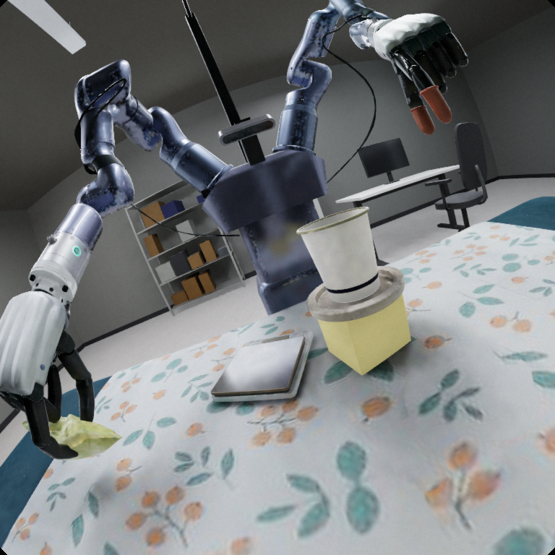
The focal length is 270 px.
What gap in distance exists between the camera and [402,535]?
88mm

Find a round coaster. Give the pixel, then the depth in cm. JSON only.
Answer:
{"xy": [352, 311], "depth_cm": 21.8}

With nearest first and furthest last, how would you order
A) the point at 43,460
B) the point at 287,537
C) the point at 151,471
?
1. the point at 287,537
2. the point at 151,471
3. the point at 43,460

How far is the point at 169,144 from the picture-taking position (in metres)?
0.533

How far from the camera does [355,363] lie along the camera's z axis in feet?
0.814

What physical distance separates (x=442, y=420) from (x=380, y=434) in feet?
0.162

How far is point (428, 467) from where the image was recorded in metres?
0.123

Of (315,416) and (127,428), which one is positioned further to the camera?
(127,428)

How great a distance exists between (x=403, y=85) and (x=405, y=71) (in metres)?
0.092

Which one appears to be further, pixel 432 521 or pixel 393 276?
pixel 393 276

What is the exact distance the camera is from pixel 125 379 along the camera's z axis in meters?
0.434

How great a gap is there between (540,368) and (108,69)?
0.642m

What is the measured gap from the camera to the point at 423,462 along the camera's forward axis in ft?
0.426

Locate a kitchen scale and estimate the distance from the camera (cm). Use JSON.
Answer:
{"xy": [272, 360], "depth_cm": 30.2}

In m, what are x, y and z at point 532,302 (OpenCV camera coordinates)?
(0.286, 0.028, 0.201)

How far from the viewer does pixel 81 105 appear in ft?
0.921

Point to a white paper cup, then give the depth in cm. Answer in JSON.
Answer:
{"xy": [353, 277], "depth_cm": 23.2}

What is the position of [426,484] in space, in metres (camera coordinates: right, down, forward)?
(0.093, 0.130, 0.113)

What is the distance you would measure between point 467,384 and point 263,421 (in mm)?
189

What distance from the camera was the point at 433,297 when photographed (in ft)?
1.038
